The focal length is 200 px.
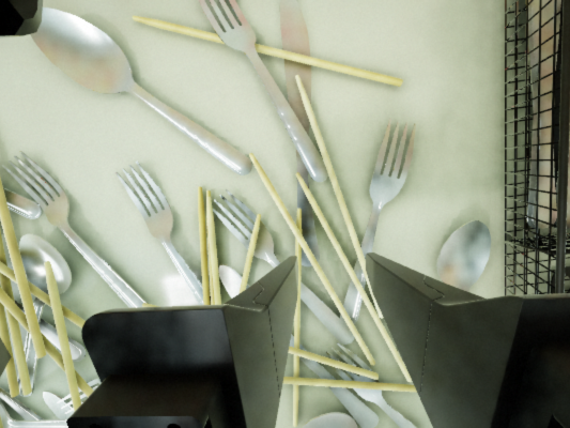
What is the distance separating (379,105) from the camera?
15.1cm

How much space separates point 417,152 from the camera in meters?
0.151

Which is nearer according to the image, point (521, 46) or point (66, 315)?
point (521, 46)

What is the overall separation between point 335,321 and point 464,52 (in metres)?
0.237

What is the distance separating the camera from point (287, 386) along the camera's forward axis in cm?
18.9

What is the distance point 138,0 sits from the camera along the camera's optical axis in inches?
6.49

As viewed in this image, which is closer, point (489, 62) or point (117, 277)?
point (489, 62)

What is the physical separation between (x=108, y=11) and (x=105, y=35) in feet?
0.079

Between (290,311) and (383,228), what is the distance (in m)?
0.117

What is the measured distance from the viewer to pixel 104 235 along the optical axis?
192mm

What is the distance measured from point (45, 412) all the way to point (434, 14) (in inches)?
19.33

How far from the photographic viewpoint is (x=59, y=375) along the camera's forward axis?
0.215m

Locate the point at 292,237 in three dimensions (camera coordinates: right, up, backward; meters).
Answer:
(0.010, -0.020, -0.172)

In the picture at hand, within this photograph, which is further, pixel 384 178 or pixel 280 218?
pixel 280 218

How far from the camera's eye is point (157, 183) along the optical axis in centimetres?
18.1

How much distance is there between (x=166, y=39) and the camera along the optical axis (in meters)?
0.166

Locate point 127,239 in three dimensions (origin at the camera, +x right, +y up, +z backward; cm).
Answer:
(-13.2, -2.2, -19.0)
